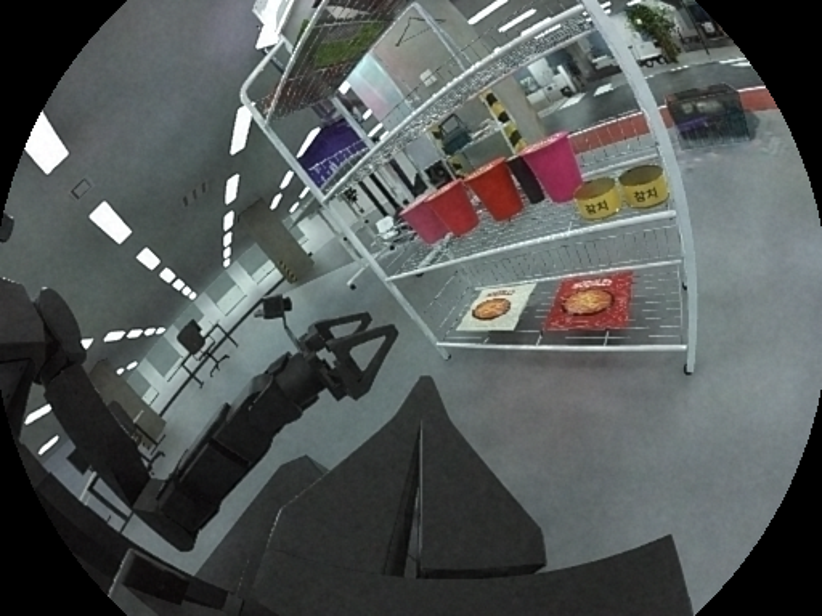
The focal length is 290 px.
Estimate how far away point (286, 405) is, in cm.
29.1
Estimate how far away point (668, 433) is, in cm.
31.6
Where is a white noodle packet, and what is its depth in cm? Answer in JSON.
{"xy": [503, 308], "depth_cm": 73.8}
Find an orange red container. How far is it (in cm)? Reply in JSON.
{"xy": [495, 178], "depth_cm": 53.0}
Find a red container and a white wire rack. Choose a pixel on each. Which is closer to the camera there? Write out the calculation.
Red container: pixel (453, 214), depth ≈ 64.8 cm
White wire rack: pixel (318, 79), depth ≈ 52.2 cm
Compare the depths: 52.2 < 64.8
Closer to the camera: white wire rack
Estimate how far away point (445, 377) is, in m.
0.83
